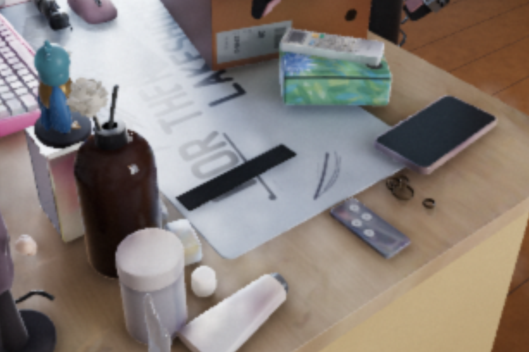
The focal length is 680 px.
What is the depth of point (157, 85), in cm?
94.3
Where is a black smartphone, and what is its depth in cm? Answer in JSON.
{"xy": [440, 126], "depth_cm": 84.9}
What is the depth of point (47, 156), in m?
0.638
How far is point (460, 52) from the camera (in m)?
2.597
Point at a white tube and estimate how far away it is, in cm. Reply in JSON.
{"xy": [235, 330], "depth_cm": 57.9}
